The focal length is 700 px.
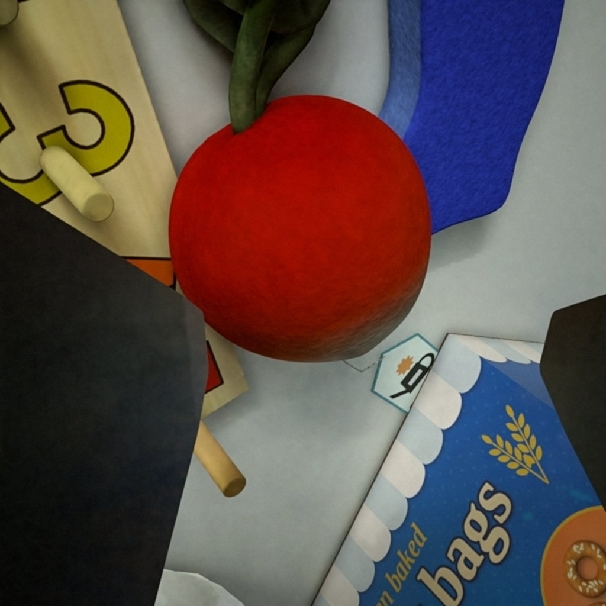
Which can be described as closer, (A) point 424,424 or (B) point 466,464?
(B) point 466,464

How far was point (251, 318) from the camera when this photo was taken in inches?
7.14

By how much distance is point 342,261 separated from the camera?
0.17 meters

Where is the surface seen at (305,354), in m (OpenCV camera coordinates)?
(0.001, 0.014, 0.192)

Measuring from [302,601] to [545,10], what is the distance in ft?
0.99

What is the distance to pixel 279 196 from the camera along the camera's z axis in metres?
0.17

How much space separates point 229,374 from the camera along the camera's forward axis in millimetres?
242

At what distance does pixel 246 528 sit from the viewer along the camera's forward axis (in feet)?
1.03

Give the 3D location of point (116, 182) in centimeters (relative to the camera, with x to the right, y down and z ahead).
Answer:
(-4.9, -3.2, 18.4)

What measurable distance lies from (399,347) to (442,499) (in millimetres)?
74

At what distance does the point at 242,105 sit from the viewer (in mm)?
184

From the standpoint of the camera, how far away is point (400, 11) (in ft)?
0.71

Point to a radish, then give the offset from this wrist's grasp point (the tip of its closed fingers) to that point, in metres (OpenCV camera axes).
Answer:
(273, 278), offset (-0.018, -0.011, 0.062)

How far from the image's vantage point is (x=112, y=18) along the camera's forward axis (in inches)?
6.45

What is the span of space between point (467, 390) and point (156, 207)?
18.0 cm

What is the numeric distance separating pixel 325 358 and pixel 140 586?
4.97 inches

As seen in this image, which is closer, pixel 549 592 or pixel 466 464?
pixel 549 592

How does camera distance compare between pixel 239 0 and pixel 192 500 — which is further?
pixel 192 500
